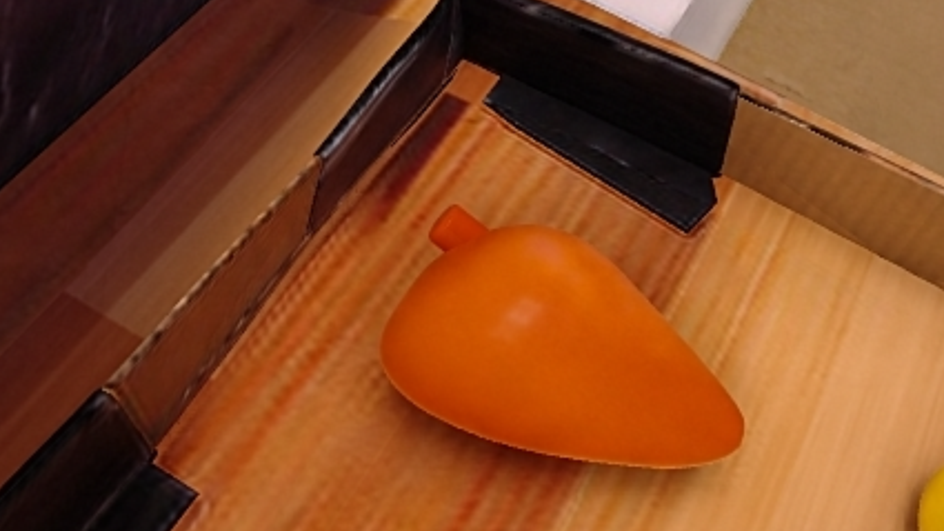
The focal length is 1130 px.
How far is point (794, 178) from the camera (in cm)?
21.1
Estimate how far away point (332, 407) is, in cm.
17.8
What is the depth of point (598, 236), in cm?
20.7
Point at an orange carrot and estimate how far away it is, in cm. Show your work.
Pixel: (500, 356)
Edges: (404, 294), (737, 405)
Size in pixels = √((737 − 404)² + (405 − 294)²) = 351 px
Actual size ≈ 5.1 cm
Depth = focal length × actual size ÷ size in pixels = 1130 × 5.1 ÷ 351 = 16.4 cm
